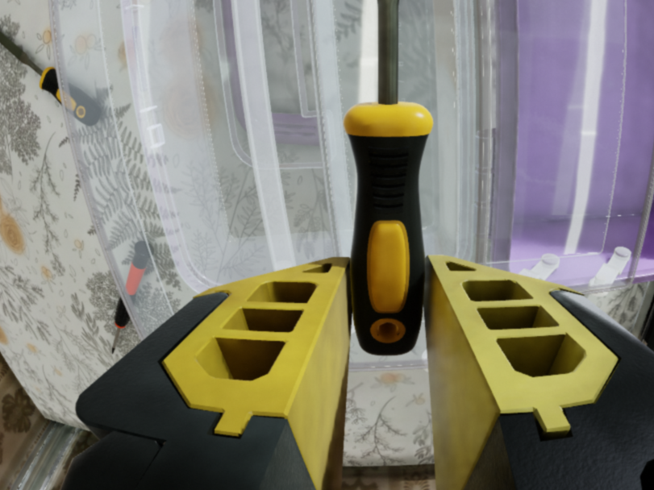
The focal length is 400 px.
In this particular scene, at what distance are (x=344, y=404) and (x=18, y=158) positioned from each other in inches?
13.09

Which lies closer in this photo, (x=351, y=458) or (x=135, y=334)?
(x=135, y=334)

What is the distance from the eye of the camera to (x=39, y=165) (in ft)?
0.855

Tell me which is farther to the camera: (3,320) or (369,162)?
(3,320)

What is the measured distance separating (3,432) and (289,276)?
0.609 metres

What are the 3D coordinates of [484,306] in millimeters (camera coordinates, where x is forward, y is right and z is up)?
(60, 25, -10)

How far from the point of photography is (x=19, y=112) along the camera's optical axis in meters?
0.241

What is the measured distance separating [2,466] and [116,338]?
0.353 metres

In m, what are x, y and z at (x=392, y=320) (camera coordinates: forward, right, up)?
(0.088, 0.015, -0.017)

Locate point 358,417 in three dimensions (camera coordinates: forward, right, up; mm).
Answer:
(345, 25, -160)

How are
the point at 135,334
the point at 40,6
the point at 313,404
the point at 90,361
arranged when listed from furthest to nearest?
the point at 90,361
the point at 135,334
the point at 40,6
the point at 313,404

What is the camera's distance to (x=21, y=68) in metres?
0.225

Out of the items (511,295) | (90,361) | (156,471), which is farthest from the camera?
(90,361)

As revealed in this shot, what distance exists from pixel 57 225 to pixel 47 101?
0.102 m

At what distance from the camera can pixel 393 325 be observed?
0.310 feet

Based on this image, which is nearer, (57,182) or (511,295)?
(511,295)

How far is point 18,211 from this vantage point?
284 millimetres

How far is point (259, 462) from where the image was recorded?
0.101 ft

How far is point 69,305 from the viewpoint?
12.83 inches

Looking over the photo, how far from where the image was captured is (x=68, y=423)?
444 mm

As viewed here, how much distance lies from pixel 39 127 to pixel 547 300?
0.334m

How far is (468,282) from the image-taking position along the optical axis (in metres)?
0.073

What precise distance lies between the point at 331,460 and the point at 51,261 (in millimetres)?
347
